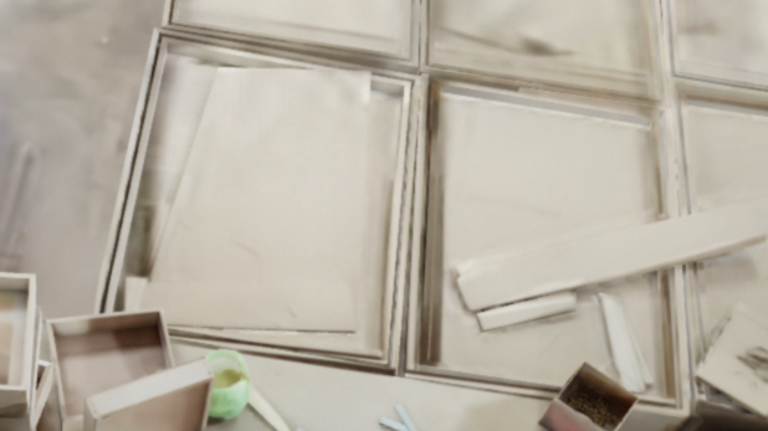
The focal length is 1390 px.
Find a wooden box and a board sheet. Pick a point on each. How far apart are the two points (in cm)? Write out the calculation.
Wooden box: at (182, 414), depth ~ 225.9 cm
Board sheet: at (250, 247), depth ~ 257.4 cm
Gap across the image ~ 31.7 cm
Depth gap = 257.4 - 225.9 = 31.5 cm
Distance = sqrt(gap across the image**2 + depth gap**2) = sqrt(31.7**2 + 31.5**2) = 44.7 cm
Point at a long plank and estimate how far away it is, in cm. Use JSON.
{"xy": [548, 265], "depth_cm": 263.8}
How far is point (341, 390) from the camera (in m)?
2.431
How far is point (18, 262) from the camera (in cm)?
340.1
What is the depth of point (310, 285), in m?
2.557
